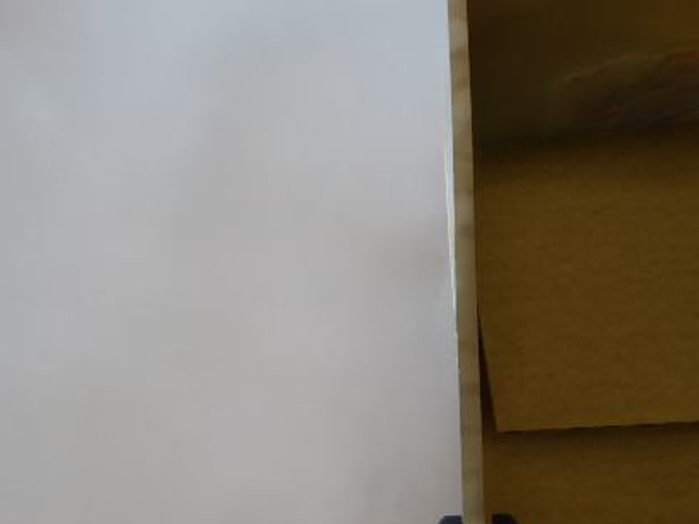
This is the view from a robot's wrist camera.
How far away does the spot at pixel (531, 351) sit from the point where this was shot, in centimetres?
Approx. 15.2 cm.

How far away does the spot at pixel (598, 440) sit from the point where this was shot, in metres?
Approx. 0.152 m.

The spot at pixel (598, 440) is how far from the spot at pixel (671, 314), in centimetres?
Approx. 3.4 cm.

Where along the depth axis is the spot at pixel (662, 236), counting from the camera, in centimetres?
Approx. 15.3 cm.

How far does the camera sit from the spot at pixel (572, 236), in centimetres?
Approx. 15.8 cm.

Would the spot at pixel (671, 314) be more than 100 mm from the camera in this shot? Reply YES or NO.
YES.

